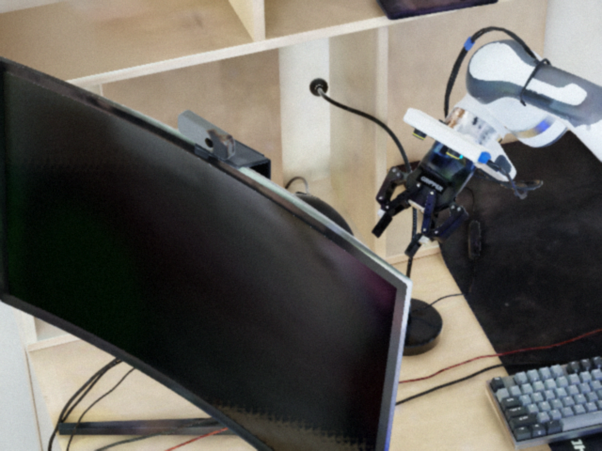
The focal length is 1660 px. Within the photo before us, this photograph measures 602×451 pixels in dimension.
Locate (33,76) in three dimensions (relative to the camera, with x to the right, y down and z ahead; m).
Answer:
(-0.366, -0.204, 2.266)

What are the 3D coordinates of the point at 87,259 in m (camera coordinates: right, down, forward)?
(-0.306, 0.049, 2.382)

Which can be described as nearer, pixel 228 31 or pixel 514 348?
pixel 228 31

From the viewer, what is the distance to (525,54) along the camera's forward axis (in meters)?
2.310

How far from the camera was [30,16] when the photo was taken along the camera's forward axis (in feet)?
8.261

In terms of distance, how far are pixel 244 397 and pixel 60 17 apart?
66.4 cm

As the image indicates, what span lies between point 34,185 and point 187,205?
287 mm

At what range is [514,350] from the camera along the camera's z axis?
2619 mm

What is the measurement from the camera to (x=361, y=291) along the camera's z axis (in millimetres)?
2006

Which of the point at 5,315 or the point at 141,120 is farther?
the point at 5,315

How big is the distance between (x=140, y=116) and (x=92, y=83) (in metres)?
0.228

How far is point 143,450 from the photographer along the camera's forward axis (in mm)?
2475

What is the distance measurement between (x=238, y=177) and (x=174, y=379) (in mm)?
408

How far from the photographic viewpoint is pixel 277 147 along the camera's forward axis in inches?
113.07

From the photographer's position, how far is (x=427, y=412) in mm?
2528

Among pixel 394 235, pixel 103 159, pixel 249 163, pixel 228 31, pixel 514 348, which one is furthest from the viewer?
pixel 394 235

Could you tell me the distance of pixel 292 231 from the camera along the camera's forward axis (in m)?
2.072
